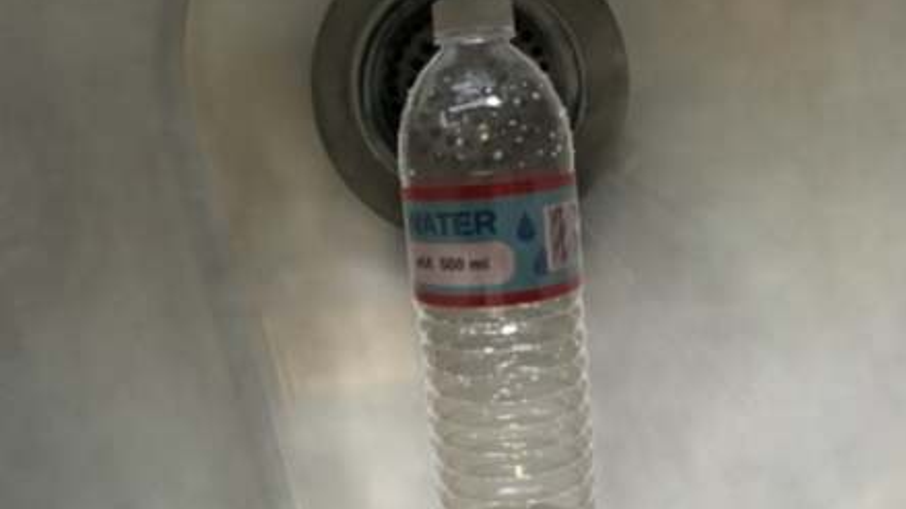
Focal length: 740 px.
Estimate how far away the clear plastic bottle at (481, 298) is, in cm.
25.5
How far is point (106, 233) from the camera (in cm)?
22.2
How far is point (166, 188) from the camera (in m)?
0.263
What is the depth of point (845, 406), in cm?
30.7
